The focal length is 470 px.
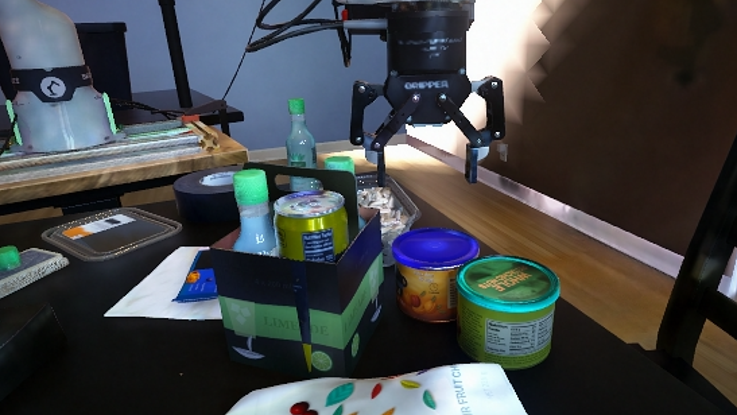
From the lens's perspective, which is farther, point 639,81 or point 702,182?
point 639,81

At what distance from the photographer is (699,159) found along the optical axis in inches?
71.07

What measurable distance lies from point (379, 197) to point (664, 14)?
185.7cm

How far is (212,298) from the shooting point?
20.21 inches

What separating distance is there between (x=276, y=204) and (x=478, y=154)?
0.21m

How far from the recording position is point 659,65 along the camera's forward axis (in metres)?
1.92

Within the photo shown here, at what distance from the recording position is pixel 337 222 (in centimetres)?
35.6

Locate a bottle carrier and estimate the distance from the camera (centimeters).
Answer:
(271,313), 38.5 centimeters

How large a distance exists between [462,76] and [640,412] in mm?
313

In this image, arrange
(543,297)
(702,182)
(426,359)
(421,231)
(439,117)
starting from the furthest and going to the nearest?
(702,182)
(421,231)
(439,117)
(426,359)
(543,297)

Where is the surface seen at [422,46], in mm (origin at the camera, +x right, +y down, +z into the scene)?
(46, -138, 406)

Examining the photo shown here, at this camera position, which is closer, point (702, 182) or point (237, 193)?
point (237, 193)

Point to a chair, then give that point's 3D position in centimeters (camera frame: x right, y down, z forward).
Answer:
[730,231], at (57.0, 3.7, 71.8)

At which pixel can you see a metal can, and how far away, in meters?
(297, 240), 0.350 meters

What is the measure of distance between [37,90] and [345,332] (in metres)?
0.78

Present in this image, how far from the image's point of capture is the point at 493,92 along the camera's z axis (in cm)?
44.2

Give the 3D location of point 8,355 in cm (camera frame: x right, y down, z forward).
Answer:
(-29.7, 12.2, 40.7)

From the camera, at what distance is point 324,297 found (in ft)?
1.18

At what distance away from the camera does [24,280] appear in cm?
58.0

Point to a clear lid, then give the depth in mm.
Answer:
[115,241], 686 mm

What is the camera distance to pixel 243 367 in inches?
16.41

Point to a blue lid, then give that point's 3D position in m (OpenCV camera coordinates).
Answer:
[461,248], at (0.092, 0.041, 0.466)
